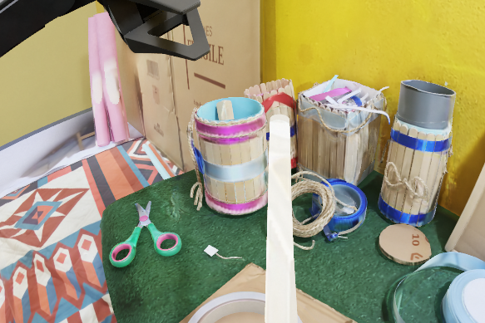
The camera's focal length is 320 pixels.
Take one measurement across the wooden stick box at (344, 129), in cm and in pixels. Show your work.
True size ~ 11.1 cm
Opposite edges: (297, 119), (378, 137)
Size in the image = sqrt((378 - 297)**2 + (137 - 119)**2) = 83 px
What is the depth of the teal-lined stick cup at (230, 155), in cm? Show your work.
True size ~ 8.5 cm
Opposite edges: (192, 157), (267, 154)
Size in the image = sqrt((267 - 192)**2 + (157 - 154)**2) = 75 px
Distance = focal length * true size / size in the image = 320 * 8.5 / 75 = 36.3 cm
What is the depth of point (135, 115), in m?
1.334
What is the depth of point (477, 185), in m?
0.288
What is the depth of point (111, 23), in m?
1.017
